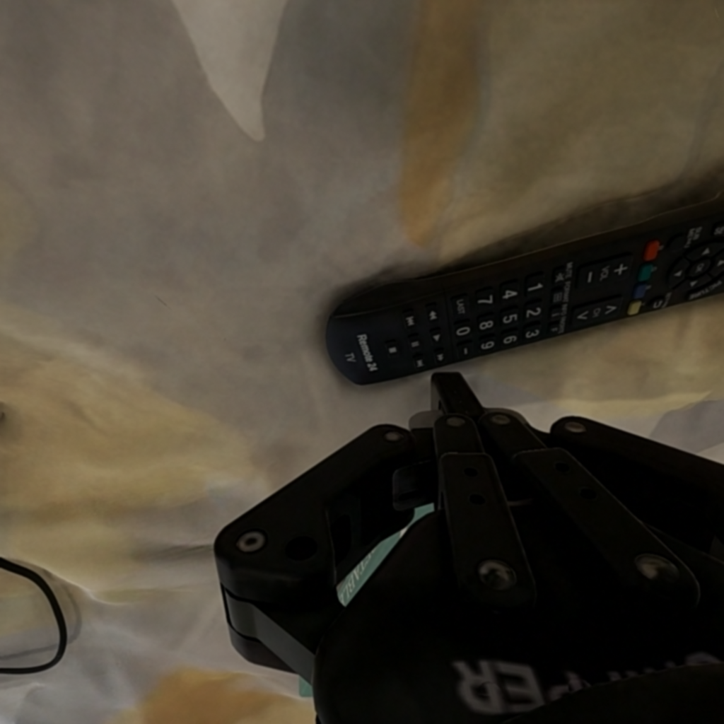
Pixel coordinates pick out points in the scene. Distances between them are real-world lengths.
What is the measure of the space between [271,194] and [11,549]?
0.837 feet

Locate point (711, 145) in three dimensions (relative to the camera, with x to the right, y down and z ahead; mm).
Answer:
(137, -85, 171)

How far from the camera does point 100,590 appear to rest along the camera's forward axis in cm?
28.2

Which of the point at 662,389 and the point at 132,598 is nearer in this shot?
the point at 662,389

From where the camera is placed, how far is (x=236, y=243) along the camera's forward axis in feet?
0.56

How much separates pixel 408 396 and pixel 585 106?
0.15 meters

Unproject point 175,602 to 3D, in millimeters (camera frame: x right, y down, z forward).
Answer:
(-140, 181, 329)

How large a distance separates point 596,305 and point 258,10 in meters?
0.17

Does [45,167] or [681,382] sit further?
[681,382]

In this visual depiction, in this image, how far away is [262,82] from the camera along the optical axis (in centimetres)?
15.4

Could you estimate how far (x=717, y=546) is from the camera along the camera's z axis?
9.1cm

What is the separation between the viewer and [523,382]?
0.24 meters

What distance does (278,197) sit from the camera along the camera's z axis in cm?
17.1

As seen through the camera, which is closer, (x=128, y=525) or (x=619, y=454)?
(x=619, y=454)

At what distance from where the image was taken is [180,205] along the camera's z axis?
17.4 centimetres

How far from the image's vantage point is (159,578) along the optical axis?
0.28 m

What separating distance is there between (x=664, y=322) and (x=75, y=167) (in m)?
0.27
